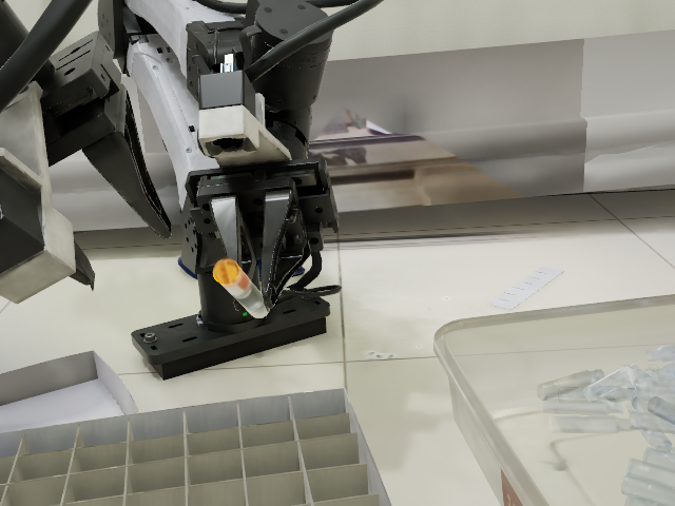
Q1. Is the distance from the camera to the glass phial at (566, 382) greater than the distance to the white slotted strip at (536, 286)? Reply YES or NO.
A1. NO

Q2. camera to the glass vial at (592, 423) distance pls
Give it in centimetres.
A2. 64.5

Q3. how far is the glass phial at (566, 382) from the point at (146, 443) in real life
Give it in centimetres.
A3. 46.1

